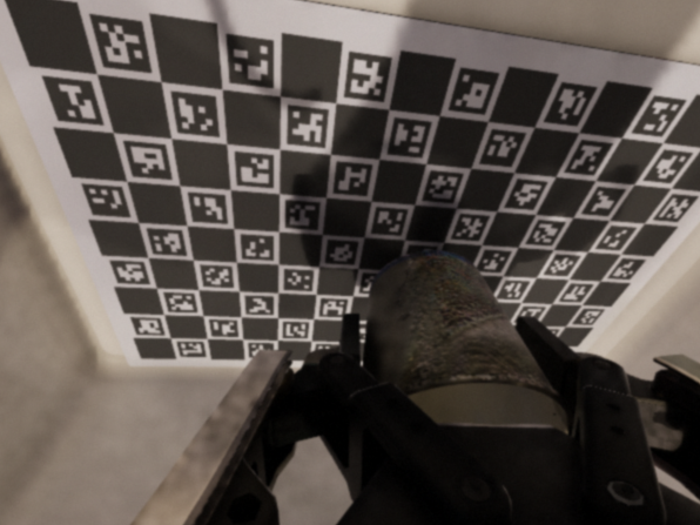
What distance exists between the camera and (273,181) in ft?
0.52

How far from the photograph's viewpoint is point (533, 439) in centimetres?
8.6

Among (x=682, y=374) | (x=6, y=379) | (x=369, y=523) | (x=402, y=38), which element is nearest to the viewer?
(x=369, y=523)

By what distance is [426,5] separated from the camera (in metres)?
0.12

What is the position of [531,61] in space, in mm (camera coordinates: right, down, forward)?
(65, -72, 134)

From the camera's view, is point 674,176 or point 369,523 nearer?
point 369,523

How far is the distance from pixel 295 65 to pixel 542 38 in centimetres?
8.8

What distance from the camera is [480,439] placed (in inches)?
3.39

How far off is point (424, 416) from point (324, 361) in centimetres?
4.0

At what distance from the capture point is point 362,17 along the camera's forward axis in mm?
122

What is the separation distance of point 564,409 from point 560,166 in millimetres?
103

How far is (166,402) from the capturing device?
22.0cm

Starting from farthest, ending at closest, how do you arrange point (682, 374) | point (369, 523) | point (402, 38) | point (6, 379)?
point (6, 379) → point (402, 38) → point (682, 374) → point (369, 523)

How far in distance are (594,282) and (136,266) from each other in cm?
24.3

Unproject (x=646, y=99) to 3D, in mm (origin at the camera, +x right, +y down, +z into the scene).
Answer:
(116, -64, 145)

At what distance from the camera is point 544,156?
0.16 meters

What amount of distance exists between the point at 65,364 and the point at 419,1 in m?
0.24

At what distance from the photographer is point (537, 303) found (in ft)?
0.72

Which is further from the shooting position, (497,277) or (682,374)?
(497,277)

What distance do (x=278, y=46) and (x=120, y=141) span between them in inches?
2.74

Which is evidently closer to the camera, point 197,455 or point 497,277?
point 197,455

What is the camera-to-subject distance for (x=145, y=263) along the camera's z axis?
0.18 meters

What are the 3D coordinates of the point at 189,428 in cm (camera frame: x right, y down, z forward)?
(-8.9, 9.2, 21.1)
